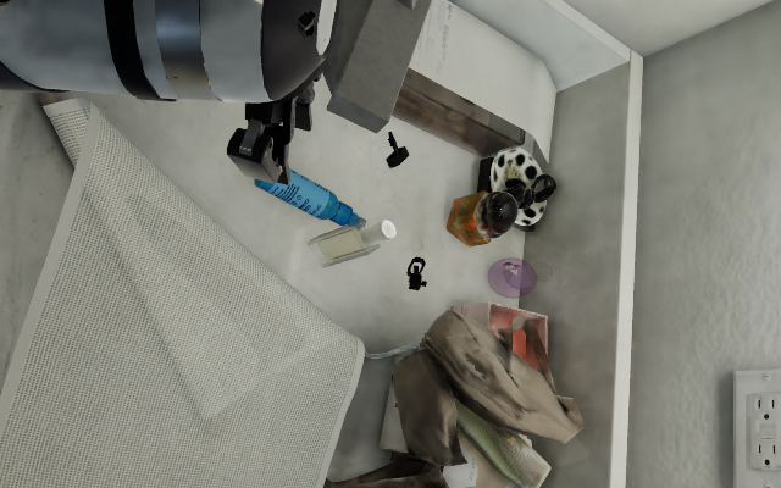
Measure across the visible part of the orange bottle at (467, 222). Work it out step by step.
True size ≈ 6.2 cm
Endpoints: (466, 195), (469, 246)
Apparent size = √((469 - 466)² + (246 - 195)²) = 51 px
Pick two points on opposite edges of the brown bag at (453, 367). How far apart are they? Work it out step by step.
True size ≈ 14.6 cm
Endpoints: (453, 311), (453, 465)
Apparent size = 465 - 311 = 154 px
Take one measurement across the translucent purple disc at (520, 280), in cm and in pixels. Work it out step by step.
True size ≈ 4.4 cm
Endpoints: (519, 297), (523, 261)
Apparent size = √((523 - 519)² + (297 - 261)²) = 36 px
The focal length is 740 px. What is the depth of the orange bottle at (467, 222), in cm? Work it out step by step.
Distance from the camera = focal length × true size / apparent size = 740 × 6.2 / 51 = 90.0 cm
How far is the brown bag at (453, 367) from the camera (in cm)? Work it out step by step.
Distance from the camera = focal length × true size / apparent size = 740 × 14.6 / 154 = 70.2 cm
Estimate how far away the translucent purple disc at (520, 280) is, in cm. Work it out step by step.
Distance from the camera = focal length × true size / apparent size = 740 × 4.4 / 36 = 90.4 cm
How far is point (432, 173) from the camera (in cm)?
88.1
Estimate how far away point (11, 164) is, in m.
0.604
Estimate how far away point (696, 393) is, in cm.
72.6
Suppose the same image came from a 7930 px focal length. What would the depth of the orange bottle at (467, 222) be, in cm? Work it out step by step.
Distance from the camera = focal length × true size / apparent size = 7930 × 6.2 / 51 = 964.0 cm
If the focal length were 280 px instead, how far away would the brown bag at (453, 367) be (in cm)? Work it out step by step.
Distance from the camera = focal length × true size / apparent size = 280 × 14.6 / 154 = 26.5 cm
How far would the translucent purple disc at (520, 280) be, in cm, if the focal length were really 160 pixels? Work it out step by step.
Distance from the camera = focal length × true size / apparent size = 160 × 4.4 / 36 = 19.6 cm
